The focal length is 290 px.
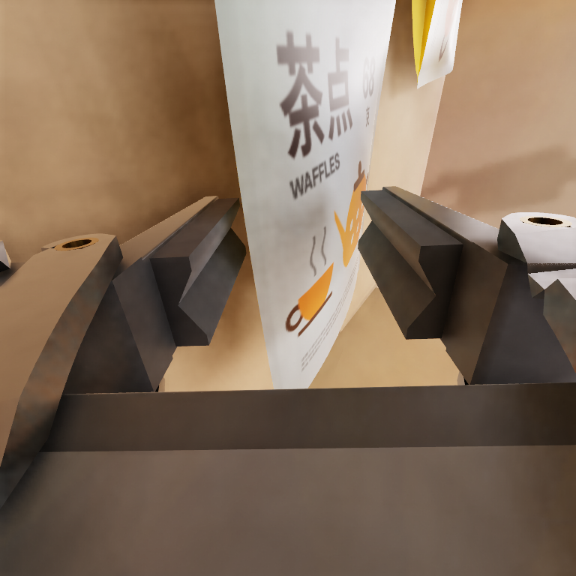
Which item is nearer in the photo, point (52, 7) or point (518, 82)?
point (52, 7)

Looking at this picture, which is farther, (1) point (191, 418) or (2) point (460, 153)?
(2) point (460, 153)

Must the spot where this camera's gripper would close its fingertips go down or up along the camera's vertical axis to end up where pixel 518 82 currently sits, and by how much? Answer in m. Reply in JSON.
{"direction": "up", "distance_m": 0.360}

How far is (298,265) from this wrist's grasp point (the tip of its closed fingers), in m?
0.016

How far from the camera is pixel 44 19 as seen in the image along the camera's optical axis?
6.6 cm

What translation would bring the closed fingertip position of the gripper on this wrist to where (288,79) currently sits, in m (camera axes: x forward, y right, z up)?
(-0.029, -0.005, 0.032)

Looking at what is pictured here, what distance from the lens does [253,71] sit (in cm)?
6.6

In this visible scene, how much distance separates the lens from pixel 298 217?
100mm

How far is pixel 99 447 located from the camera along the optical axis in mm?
20

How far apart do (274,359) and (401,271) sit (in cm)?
6.5

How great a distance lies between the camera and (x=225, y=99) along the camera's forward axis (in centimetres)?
11.2

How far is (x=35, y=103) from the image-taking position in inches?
2.72

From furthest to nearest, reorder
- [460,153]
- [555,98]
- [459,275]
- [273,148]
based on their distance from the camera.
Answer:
[460,153] > [555,98] > [273,148] > [459,275]

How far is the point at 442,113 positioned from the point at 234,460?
81.2 centimetres

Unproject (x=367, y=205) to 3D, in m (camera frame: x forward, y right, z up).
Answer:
(0.092, 0.025, 0.026)

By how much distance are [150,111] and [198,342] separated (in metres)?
0.075

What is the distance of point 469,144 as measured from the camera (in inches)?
25.50

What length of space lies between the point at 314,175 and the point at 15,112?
0.080 metres

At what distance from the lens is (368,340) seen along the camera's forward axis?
33.6 cm

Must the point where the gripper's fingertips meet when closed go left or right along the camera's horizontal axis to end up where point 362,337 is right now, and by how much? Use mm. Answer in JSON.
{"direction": "right", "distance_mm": 82}

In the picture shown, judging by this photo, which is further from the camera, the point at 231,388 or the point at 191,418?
the point at 231,388

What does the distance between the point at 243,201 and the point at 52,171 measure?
0.050 metres

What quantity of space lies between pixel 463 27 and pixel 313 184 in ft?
2.327

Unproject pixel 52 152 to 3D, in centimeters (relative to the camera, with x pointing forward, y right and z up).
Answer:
(7.4, -6.0, 3.4)

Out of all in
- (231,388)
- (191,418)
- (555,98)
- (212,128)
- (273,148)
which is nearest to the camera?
(191,418)

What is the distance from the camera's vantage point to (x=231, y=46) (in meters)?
0.058

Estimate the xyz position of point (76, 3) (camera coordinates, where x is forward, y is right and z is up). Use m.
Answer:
(0.069, -0.050, 0.067)
